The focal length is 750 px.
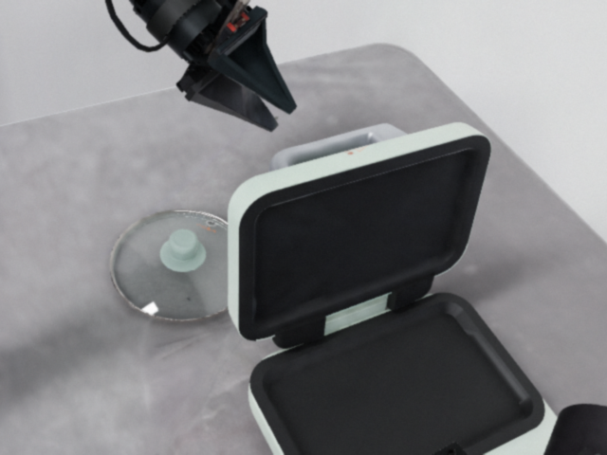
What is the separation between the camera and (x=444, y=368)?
746mm

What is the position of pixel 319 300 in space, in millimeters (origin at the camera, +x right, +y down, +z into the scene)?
(15, 69, 712)

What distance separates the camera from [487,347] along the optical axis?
2.503 ft

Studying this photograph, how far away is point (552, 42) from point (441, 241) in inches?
13.93

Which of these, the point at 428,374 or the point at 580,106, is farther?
the point at 580,106

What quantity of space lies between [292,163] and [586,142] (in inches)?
18.32

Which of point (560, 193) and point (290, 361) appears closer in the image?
point (290, 361)

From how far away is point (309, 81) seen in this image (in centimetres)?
109.9

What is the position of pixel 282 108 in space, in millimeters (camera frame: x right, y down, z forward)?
(-18, -101, 643)

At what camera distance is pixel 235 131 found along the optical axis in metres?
1.01

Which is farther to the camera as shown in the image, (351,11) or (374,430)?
(351,11)

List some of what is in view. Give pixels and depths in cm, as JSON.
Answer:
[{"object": "lid", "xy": [181, 251], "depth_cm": 79.9}, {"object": "green breakfast machine", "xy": [392, 194], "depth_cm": 67.7}]

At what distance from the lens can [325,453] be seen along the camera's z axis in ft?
2.19

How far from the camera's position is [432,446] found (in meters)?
0.69

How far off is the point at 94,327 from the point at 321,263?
259mm

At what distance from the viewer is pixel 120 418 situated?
0.71m

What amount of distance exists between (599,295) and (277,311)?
434mm

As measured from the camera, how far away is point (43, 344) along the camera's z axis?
0.76 metres
